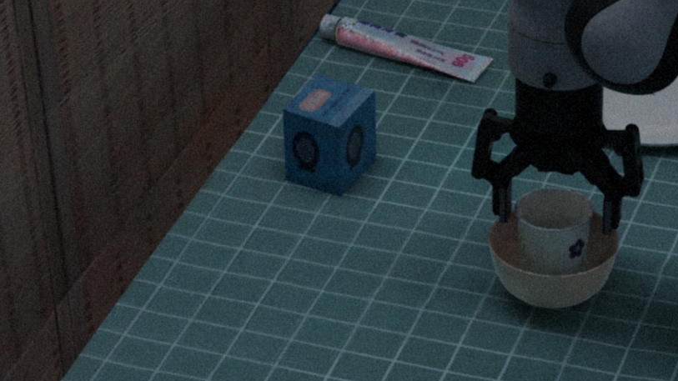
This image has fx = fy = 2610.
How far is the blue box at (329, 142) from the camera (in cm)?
254.3
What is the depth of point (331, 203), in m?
2.461
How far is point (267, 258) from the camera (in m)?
2.384
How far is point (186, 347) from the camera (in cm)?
226.9
